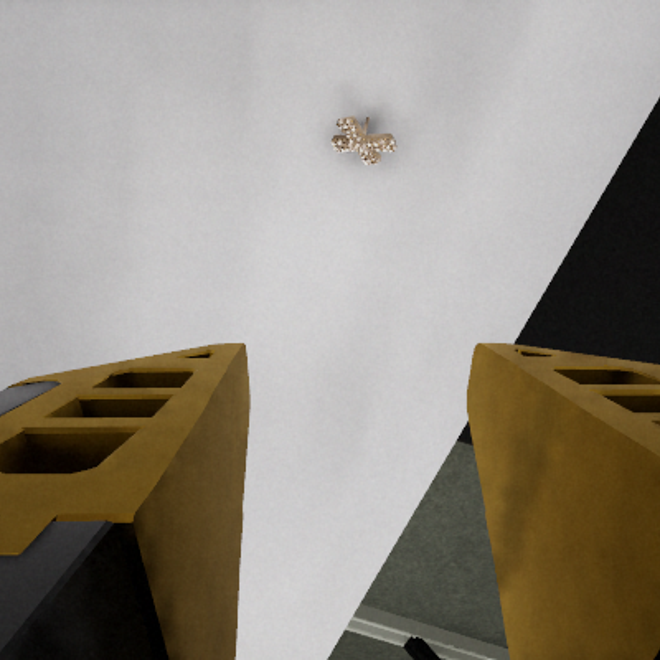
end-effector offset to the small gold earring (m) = right: 0.006, up: 0.025, forward: 0.059
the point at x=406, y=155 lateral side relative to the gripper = right
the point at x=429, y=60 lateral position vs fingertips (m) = right: 0.020
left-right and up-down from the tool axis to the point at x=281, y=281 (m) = left: 0.019, down: 0.015
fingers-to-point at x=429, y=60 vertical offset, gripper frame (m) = up: 0.045
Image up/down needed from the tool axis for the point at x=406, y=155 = up
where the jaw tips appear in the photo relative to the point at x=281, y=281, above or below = below
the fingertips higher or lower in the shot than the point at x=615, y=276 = lower
